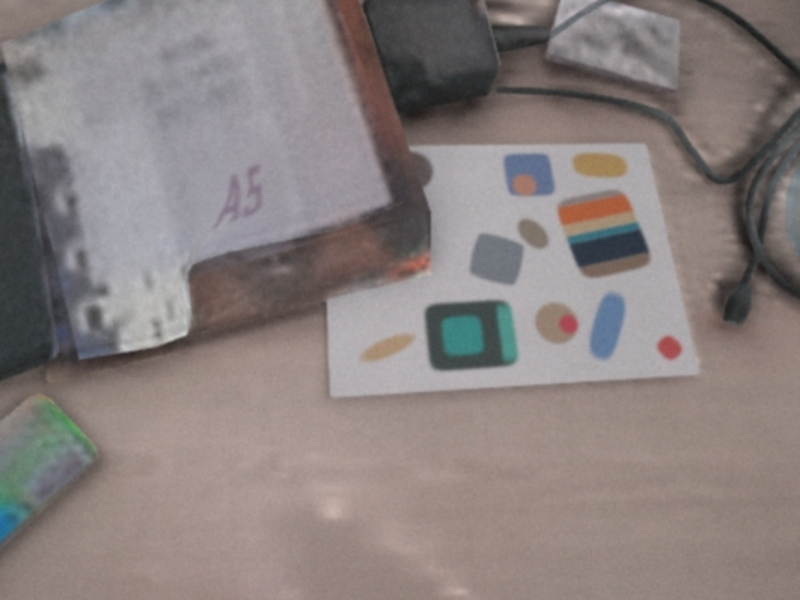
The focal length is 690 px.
Question: How wide do my fingers need to spread to hold the grey-white card near (607, 53)? (in centimetres) No need to be exact. Just the number.
Answer: 7

Question: How far are the booklet near (246, 145) and the small multicoloured block near (18, 472) from each other? (in centimetres) No need to be exact. Just the number.
Answer: 20

Question: I want the one farther from the camera, the small multicoloured block near (18, 472) or the grey-white card near (607, 53).
Answer: grey-white card

